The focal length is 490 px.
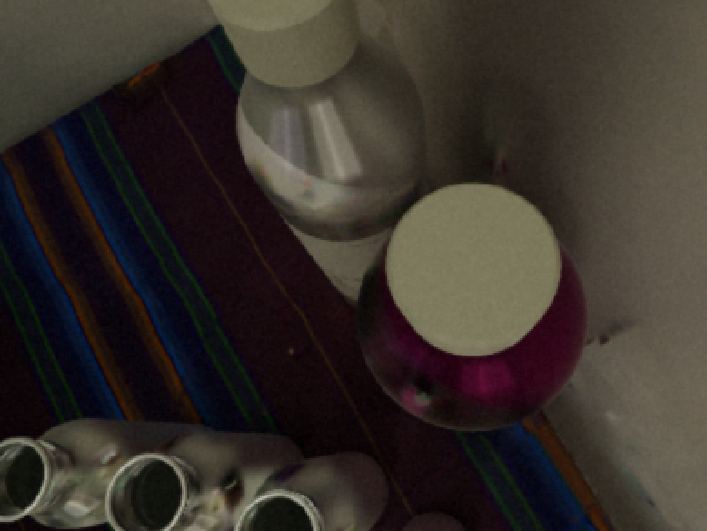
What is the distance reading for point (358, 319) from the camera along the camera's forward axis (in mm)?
177

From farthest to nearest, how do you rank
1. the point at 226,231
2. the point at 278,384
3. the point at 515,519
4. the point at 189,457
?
1. the point at 226,231
2. the point at 278,384
3. the point at 515,519
4. the point at 189,457

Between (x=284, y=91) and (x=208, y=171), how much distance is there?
11.78 inches

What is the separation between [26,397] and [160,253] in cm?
14.8

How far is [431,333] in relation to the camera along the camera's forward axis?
0.111 m

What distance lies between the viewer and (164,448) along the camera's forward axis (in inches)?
9.74

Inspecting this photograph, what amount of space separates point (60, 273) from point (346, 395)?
261mm

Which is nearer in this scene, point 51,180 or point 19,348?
point 19,348

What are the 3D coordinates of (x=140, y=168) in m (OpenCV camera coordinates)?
(-0.178, -0.081, 0.463)

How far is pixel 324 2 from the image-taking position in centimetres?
13.8

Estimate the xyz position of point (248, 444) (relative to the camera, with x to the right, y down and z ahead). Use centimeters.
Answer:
(-5.7, 10.0, 27.4)

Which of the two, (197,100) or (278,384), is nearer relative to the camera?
(278,384)

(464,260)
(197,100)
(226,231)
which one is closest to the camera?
(464,260)

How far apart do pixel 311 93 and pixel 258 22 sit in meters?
0.030

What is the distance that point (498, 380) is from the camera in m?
0.143

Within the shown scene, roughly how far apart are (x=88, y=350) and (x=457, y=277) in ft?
1.265

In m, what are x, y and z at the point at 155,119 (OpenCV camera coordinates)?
(-0.170, -0.126, 0.477)

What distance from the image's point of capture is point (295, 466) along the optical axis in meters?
0.233

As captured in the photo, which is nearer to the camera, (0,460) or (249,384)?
(0,460)

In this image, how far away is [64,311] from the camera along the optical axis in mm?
432

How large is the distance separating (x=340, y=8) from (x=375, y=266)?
78 millimetres

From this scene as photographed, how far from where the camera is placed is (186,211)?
17.31 inches

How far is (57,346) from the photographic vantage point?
0.423 m
